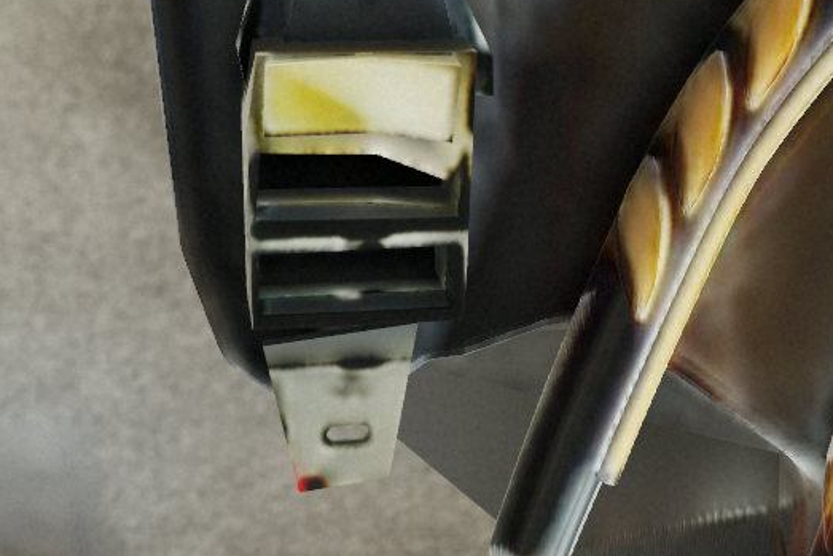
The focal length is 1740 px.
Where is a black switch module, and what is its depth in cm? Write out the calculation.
Pixel: (368, 59)
Edges: (243, 188), (471, 178)
Span in pixels = sqrt((471 - 243)**2 + (188 - 178)**2) = 228 px
Physical span ~ 3.3 cm
Depth = focal length * physical span / span in pixels = 1740 * 3.3 / 228 = 25.2 cm
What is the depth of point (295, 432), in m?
0.269
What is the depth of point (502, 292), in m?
0.277
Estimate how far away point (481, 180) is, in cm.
27.0
